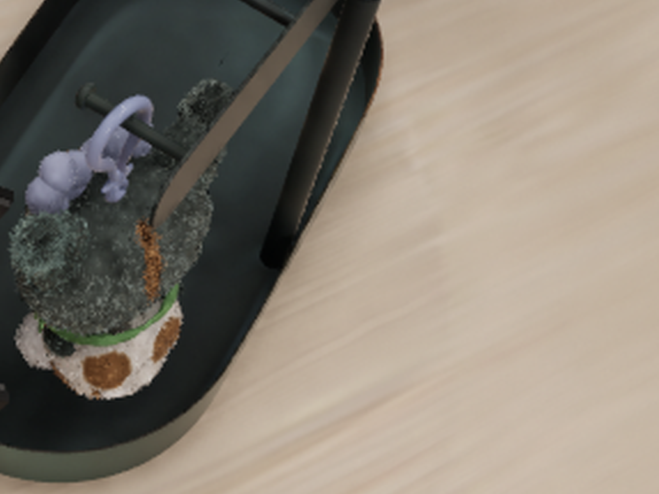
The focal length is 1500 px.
Prompt: What depth would a depth sensor at the camera report for the spot at pixel (226,286) in centimeters? Just the number.
Response: 65.2

Prompt: The spot at pixel (531,485) is how far from the camera in centimeters? Just the number.
Response: 63.3

Prompt: Depth to the spot at pixel (600,83), please. Answer in centimeters. Just the number.
Response: 75.1

Prompt: What's farther from the viewpoint: the spot at pixel (338,265) or the spot at pixel (49,465)?
Response: spot at pixel (338,265)

Prompt: How far off is the spot at pixel (630,354) from whoever took this picture in centimeters? Just the number.
Response: 67.5

Prompt: Estimate the camera's range to the spot at pixel (292,17). Answer in centimeters. Just the number.
Response: 49.1

Prompt: Judging from the image, how far is the spot at pixel (226,286) from the spot at pixel (338,265) in centimeters? Just the number.
Response: 5.3

